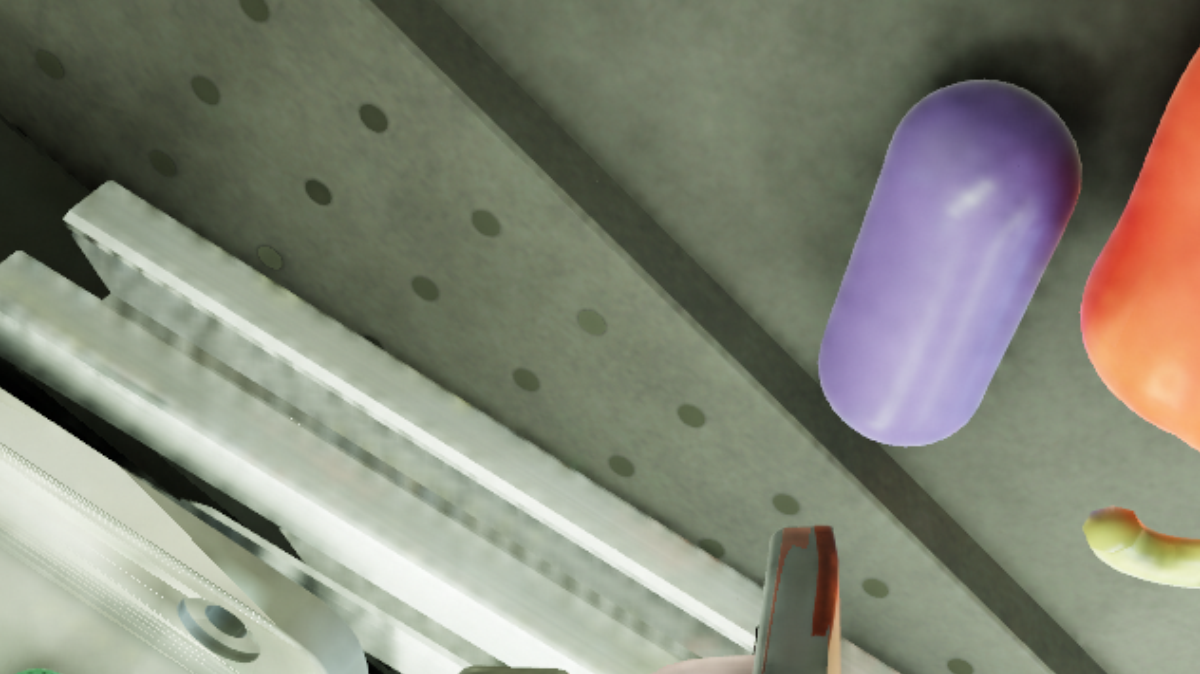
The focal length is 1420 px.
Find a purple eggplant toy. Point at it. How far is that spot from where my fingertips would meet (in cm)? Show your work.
Where the fingertips would meet: at (1109, 579), depth ≈ 16.9 cm
Purple eggplant toy: at (902, 333), depth ≈ 21.7 cm
Ahead = object depth − fingertip depth = 21.7 − 16.9 = 4.8 cm
Right of the fingertips ≈ -2.2 cm
Down from the fingertips ≈ -3.2 cm
Distance = √(ahead² + right² + down²) = √(4.8² + (-2.2)² + (-3.2)²) = 6.2 cm
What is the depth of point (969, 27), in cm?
21.1
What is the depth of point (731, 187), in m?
0.247
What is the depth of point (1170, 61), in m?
0.204
